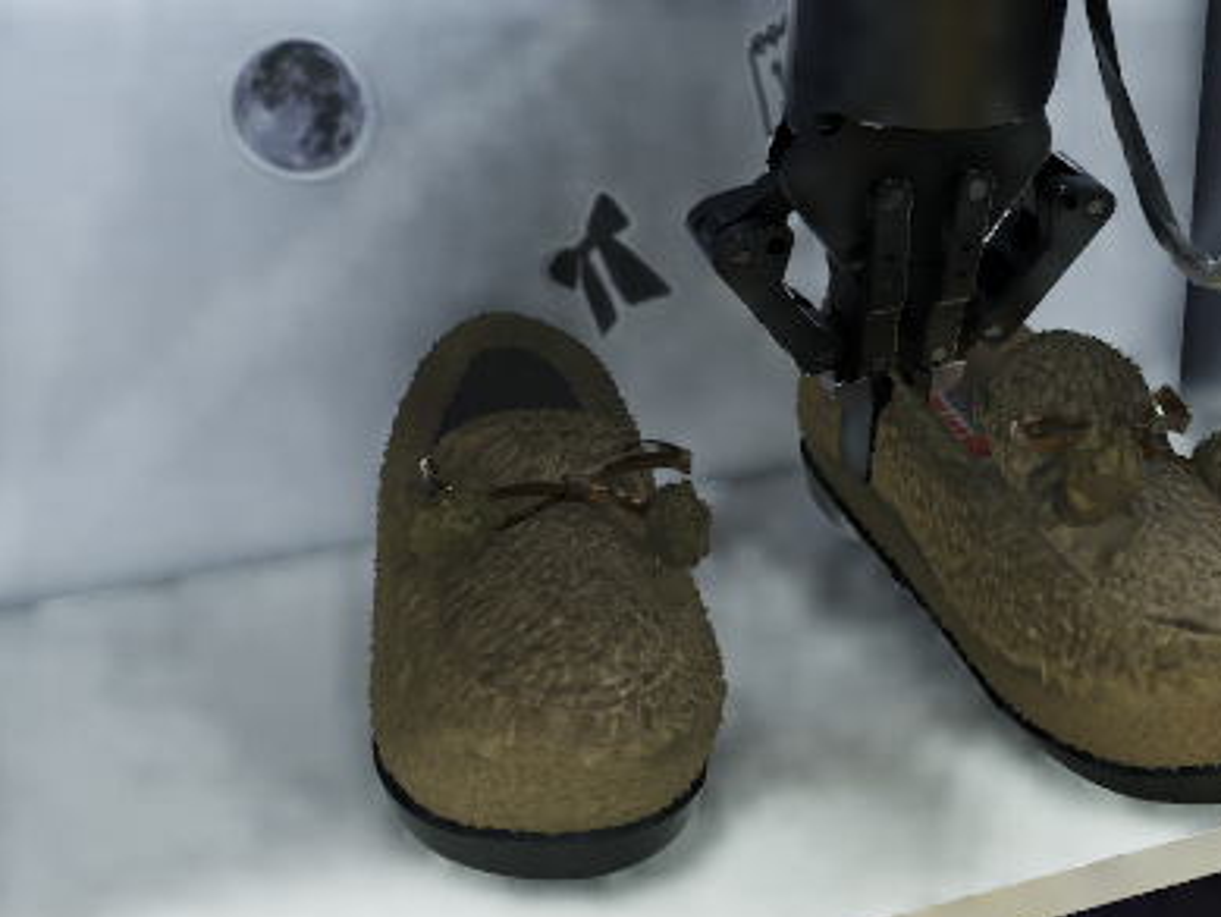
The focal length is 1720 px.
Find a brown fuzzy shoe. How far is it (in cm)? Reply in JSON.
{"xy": [1049, 450], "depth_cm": 47.2}
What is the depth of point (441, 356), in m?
0.57
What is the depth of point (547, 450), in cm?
48.3
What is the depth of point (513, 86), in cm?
59.0
